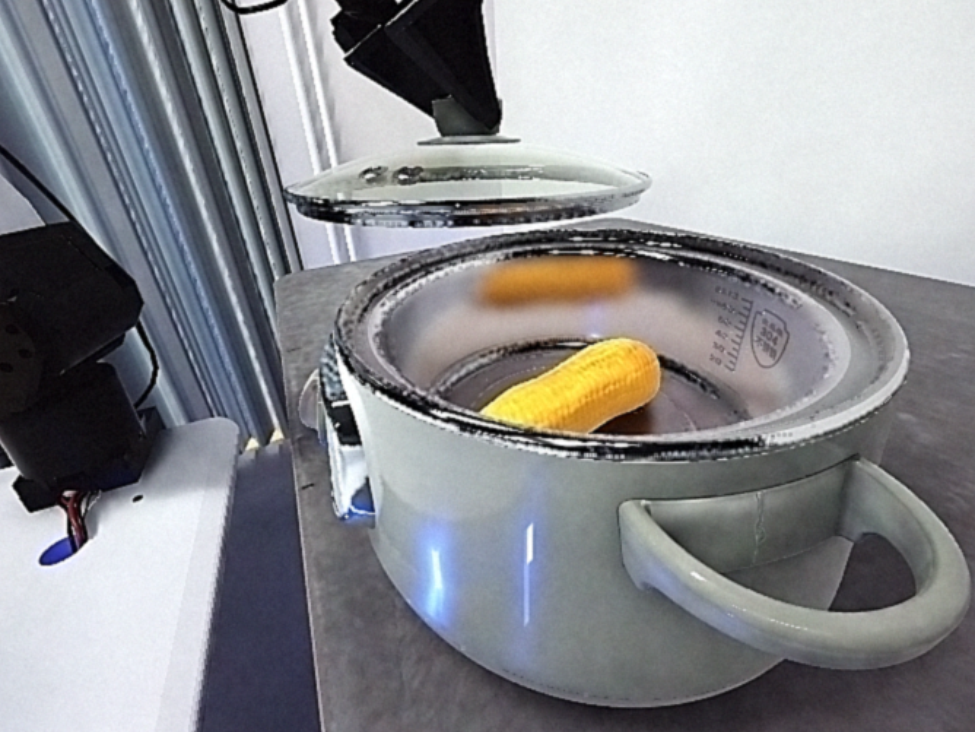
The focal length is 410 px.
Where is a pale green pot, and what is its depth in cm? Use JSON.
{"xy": [726, 541], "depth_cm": 10.4}
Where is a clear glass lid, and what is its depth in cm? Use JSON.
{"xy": [372, 190], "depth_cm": 19.1}
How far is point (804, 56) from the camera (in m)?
0.597
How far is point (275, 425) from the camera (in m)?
1.454
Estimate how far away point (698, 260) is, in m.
0.256
